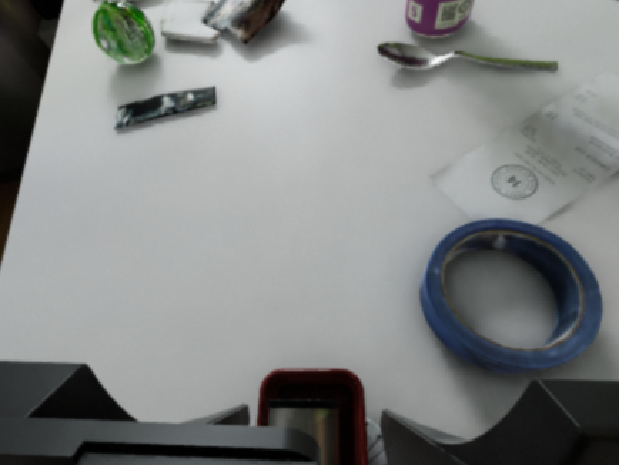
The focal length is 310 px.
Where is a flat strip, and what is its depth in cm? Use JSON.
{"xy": [124, 117], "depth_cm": 32.8}
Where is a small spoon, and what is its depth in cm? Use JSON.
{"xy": [397, 53], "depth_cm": 31.0}
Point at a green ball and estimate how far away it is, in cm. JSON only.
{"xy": [133, 46], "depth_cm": 34.4}
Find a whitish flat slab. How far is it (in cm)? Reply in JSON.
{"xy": [190, 23], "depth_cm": 37.9}
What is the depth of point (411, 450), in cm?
10.6
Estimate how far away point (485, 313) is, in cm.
20.4
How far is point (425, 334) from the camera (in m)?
0.203
